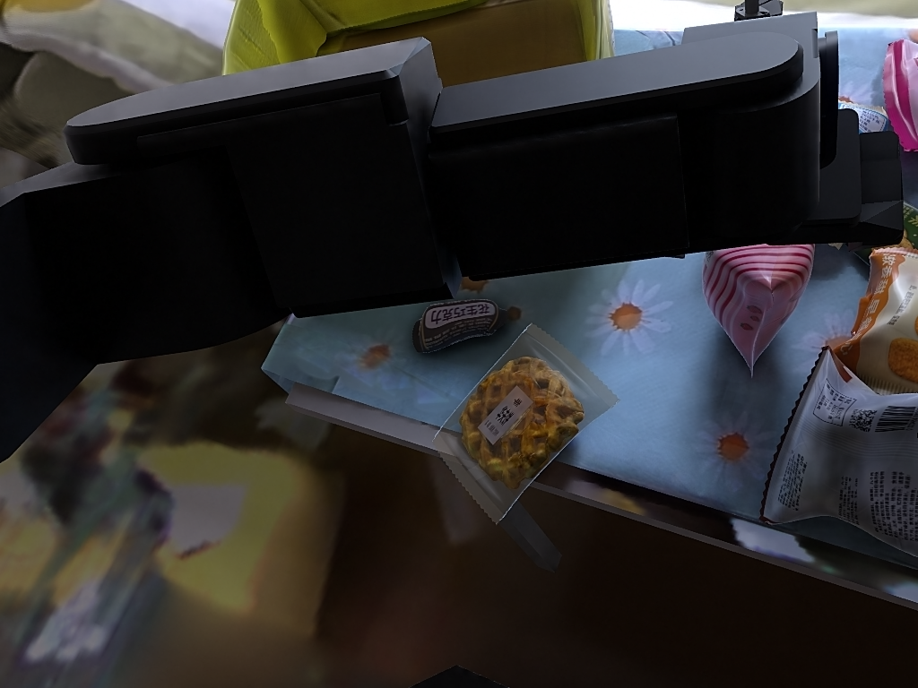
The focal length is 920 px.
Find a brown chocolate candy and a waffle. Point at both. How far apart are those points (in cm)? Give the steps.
Brown chocolate candy: at (456, 316), depth: about 72.3 cm
Waffle: at (509, 457), depth: about 64.4 cm
Gap across the image: about 10.8 cm
Depth gap = 72.3 - 64.4 = 7.9 cm
Straight-line distance = sqrt(gap across the image^2 + depth gap^2) = sqrt(10.8^2 + 7.9^2) = 13.4 cm
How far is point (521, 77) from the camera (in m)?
0.39
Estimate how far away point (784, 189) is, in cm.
36.9
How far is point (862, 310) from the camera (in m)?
0.61
